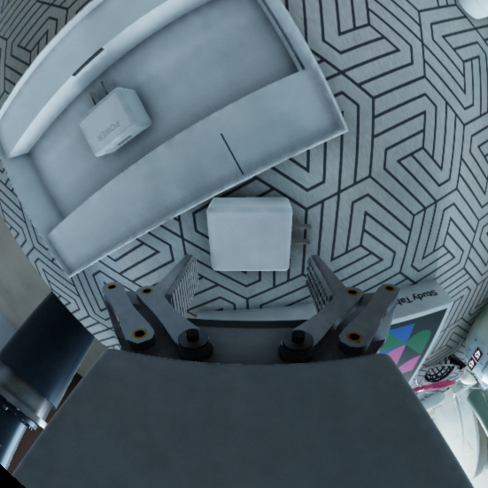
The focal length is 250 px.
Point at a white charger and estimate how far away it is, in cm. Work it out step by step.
Pixel: (238, 245)
Edges: (259, 197), (259, 270)
Span in pixels = 270 − 197 = 73 px
Physical span ≈ 5.3 cm
Depth = focal length × physical span / span in pixels = 250 × 5.3 / 73 = 18.2 cm
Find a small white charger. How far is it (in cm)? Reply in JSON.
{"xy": [123, 114], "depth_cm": 13.3}
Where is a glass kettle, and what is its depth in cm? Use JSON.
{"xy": [474, 391], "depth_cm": 17.6}
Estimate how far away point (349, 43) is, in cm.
14.2
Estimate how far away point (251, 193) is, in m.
0.185
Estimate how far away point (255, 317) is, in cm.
21.4
